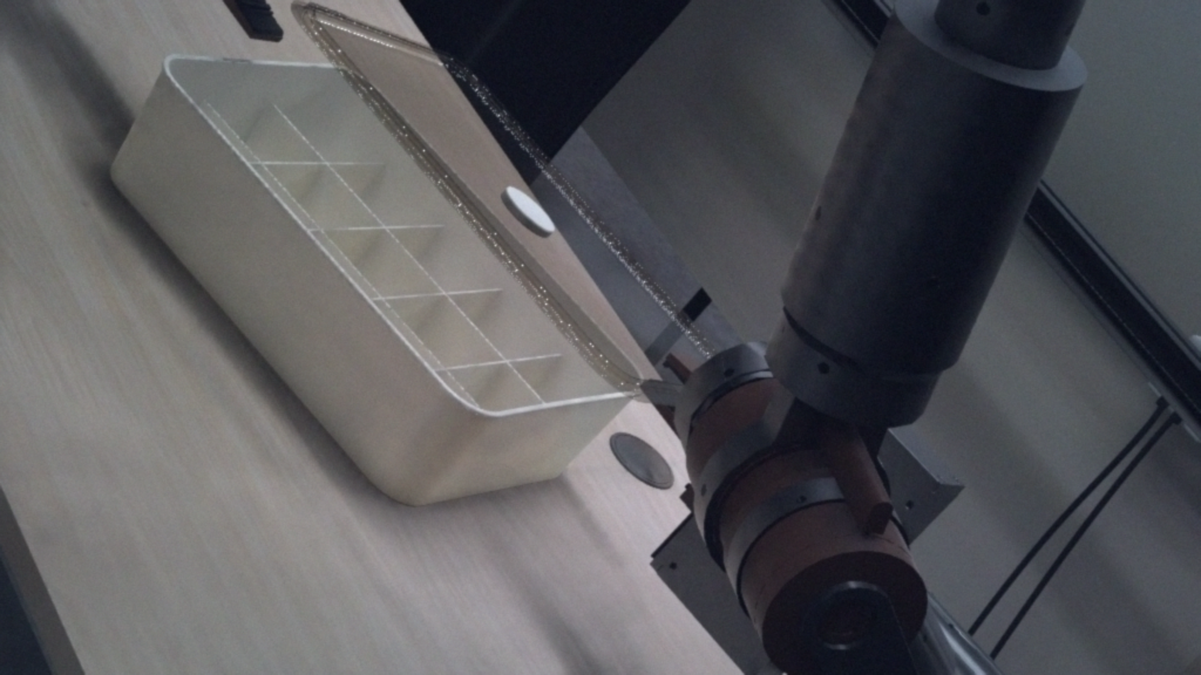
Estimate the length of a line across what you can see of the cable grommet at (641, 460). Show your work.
Real size ~ 4.9 cm
Endpoints: (612, 434), (671, 486)
Size in pixels = sqrt((671 - 612)**2 + (486 - 434)**2) = 79 px
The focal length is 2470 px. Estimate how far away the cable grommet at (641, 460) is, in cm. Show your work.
Depth = focal length * real size / size in pixels = 2470 * 4.9 / 79 = 153.2 cm
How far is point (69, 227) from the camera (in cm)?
134.8
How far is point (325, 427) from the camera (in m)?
1.347
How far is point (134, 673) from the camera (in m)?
1.087
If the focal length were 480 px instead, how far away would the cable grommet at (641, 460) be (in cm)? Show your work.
Depth = focal length * real size / size in pixels = 480 * 4.9 / 79 = 29.8 cm
